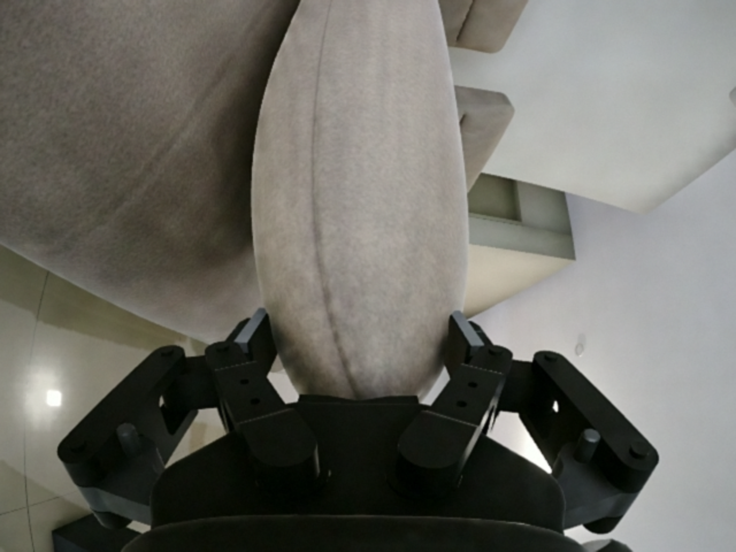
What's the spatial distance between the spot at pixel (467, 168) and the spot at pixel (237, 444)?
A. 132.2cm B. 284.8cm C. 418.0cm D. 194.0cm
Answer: A.
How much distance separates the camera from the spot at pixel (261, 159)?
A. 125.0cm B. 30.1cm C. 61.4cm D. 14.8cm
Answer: D.
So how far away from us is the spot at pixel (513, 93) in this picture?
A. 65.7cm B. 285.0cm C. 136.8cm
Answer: C.
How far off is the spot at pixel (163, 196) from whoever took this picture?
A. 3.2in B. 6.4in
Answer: B.
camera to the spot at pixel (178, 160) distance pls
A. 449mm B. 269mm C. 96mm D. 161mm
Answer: D.
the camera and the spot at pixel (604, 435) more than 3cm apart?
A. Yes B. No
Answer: A.
